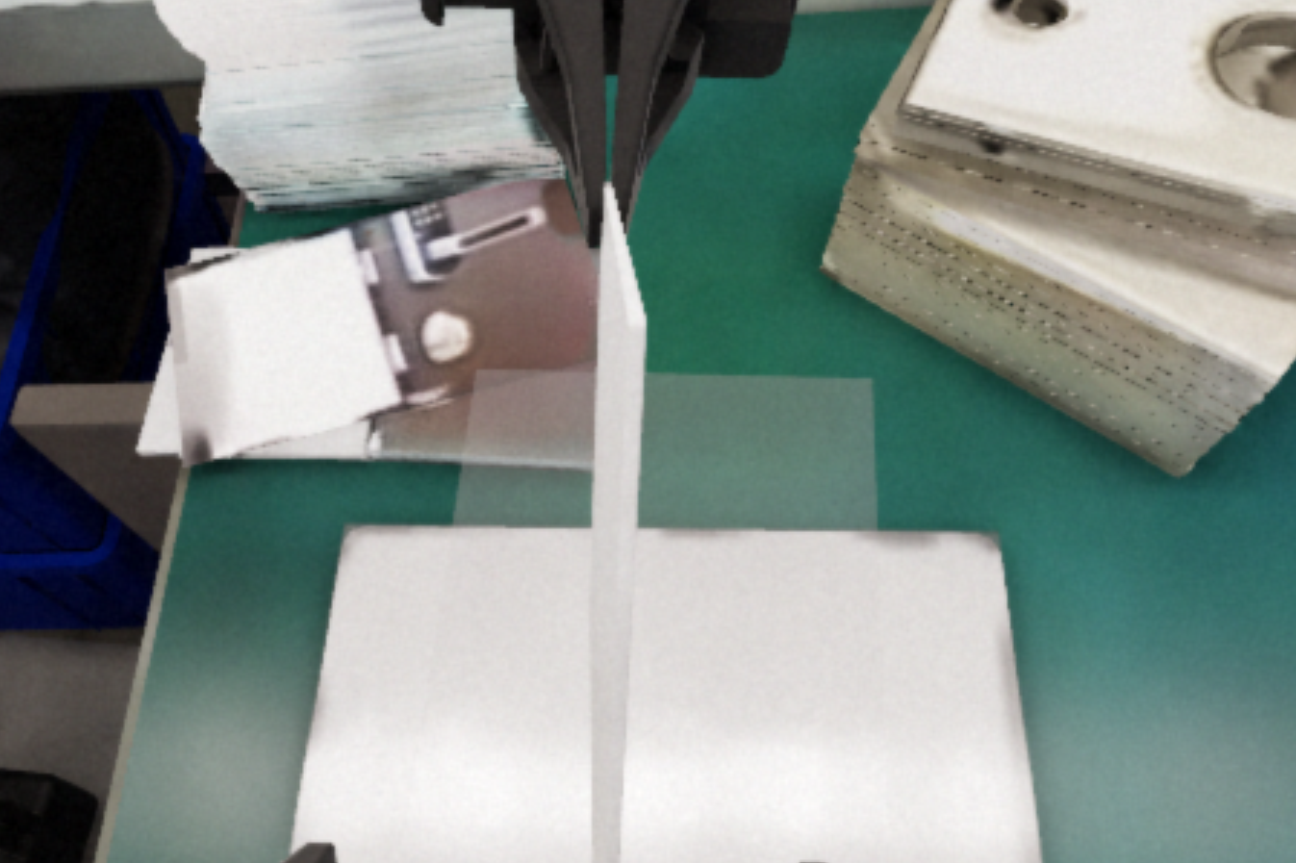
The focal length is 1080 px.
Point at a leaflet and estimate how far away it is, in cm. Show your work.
Pixel: (396, 292)
Endpoints: (173, 369), (591, 261)
Size in pixels = √((591 - 173)² + (369 - 261)²) = 432 px
True size ≈ 19.5 cm
Depth = focal length × true size / size in pixels = 1080 × 19.5 / 432 = 48.8 cm
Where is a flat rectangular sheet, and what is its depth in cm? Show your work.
Pixel: (953, 656)
Endpoints: (886, 773), (1027, 756)
Size in pixels = √((1027 - 886)² + (773 - 756)²) = 142 px
True size ≈ 4.8 cm
Depth = focal length × true size / size in pixels = 1080 × 4.8 / 142 = 36.5 cm
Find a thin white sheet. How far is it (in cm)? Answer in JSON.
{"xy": [630, 368], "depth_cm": 11.2}
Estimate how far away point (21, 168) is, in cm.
103.1
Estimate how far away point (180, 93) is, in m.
1.707
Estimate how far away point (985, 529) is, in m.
0.426
